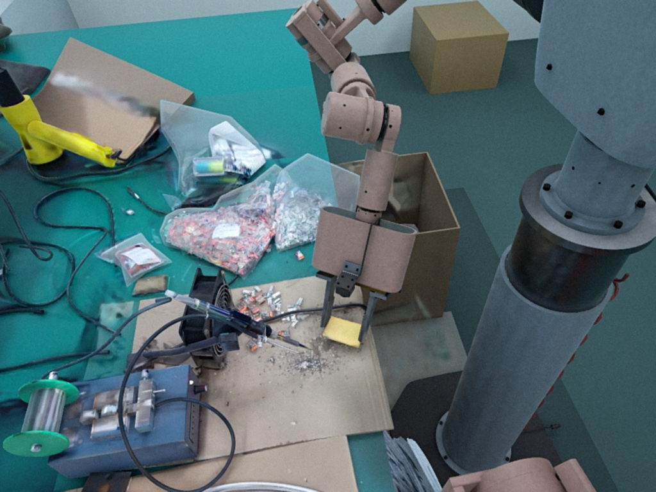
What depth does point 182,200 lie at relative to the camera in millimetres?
1035

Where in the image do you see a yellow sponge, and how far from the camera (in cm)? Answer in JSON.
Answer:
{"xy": [341, 331], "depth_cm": 75.3}

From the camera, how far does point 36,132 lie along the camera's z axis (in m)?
1.102

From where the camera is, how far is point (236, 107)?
52.29 inches

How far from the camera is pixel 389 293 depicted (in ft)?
2.309

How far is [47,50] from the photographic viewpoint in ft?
5.486

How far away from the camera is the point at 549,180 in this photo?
2.219 feet

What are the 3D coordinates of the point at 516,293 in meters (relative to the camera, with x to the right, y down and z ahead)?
(0.307, 0.077, 0.746)

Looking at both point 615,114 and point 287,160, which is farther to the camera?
point 287,160

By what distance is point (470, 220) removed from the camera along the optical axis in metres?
2.029

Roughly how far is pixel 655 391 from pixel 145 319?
1.550m

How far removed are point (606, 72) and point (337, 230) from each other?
38.3cm

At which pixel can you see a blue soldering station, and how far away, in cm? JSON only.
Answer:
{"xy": [125, 424], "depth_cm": 60.9}

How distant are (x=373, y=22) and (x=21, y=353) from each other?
2.754 ft

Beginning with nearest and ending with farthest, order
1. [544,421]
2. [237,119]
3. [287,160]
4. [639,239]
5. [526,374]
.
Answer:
[639,239]
[526,374]
[287,160]
[237,119]
[544,421]

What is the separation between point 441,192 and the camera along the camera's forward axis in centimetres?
150.1

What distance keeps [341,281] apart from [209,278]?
21.7 centimetres

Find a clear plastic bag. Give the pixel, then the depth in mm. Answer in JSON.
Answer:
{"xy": [209, 141], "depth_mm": 1095}

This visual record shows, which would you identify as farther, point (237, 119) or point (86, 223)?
point (237, 119)

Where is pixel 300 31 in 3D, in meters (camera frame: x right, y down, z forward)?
(-0.047, -0.366, 0.780)
